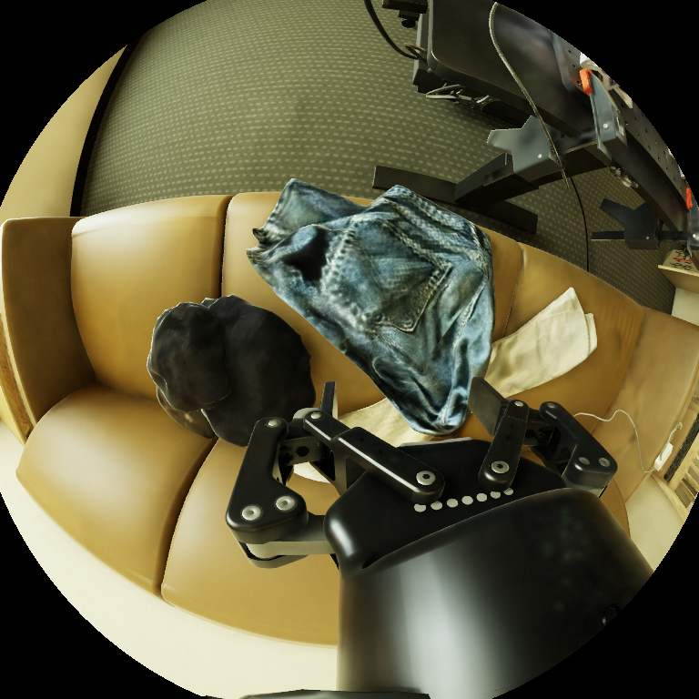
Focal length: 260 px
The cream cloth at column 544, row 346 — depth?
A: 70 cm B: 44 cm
B
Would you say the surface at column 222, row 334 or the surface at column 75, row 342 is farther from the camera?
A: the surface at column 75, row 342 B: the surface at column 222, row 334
A
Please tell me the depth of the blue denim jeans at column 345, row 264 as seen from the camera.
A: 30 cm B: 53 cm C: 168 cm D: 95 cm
A
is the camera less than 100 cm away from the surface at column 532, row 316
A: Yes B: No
A
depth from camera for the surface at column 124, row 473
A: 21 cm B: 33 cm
B
